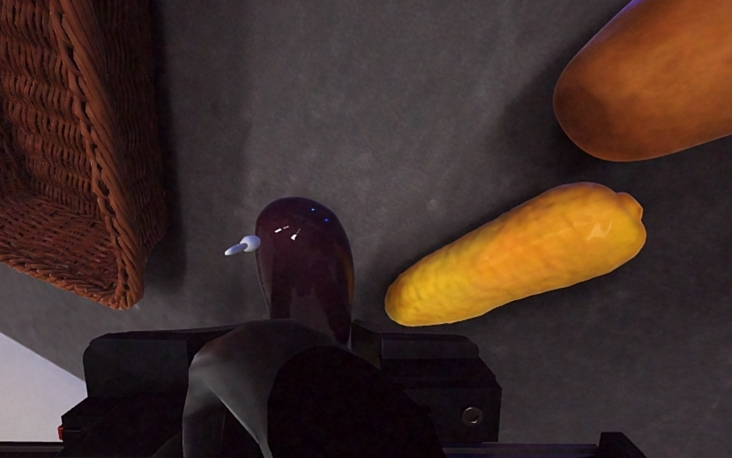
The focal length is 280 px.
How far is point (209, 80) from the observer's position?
170 mm

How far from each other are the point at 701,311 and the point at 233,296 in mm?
317

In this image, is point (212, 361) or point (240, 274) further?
point (240, 274)

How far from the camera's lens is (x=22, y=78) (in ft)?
0.605

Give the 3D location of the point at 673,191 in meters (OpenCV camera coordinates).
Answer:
(0.145, -0.017, 0.144)

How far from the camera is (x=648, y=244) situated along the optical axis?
0.510ft

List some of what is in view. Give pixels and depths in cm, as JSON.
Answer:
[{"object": "yellow vegetable", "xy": [462, 272], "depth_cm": 14.4}]

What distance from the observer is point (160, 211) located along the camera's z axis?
0.211 metres

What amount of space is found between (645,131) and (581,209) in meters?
0.034

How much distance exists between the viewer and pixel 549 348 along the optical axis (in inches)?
7.60

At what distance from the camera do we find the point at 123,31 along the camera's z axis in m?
0.147

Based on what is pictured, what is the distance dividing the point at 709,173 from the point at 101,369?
0.248 metres

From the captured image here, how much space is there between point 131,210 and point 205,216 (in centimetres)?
6.0

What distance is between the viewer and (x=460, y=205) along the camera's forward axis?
0.168m

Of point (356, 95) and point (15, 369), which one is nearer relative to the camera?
point (356, 95)

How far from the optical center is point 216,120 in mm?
179

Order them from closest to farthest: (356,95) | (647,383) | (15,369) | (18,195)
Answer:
1. (356,95)
2. (647,383)
3. (18,195)
4. (15,369)

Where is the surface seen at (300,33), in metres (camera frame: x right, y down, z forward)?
(-0.036, -0.102, 0.150)
